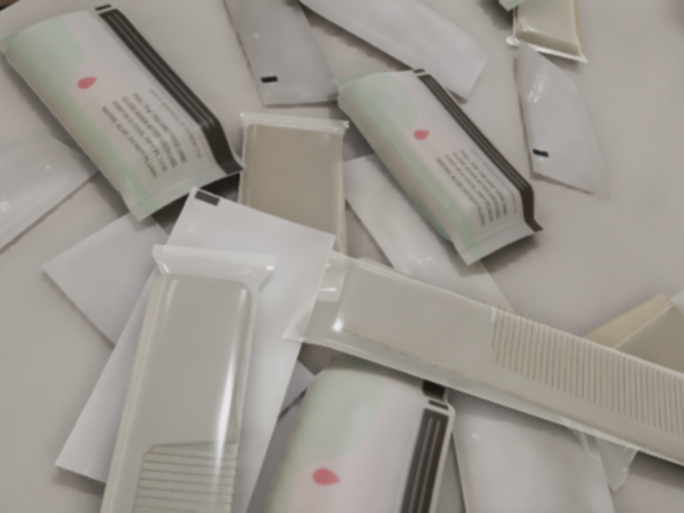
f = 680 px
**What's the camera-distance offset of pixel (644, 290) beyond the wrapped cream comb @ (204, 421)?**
9.6cm

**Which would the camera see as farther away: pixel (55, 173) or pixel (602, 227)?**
pixel (602, 227)

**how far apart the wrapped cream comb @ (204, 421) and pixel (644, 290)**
18.2cm

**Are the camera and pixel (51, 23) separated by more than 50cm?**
no

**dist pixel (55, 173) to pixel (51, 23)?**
5.8cm

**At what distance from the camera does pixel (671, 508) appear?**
21.4cm

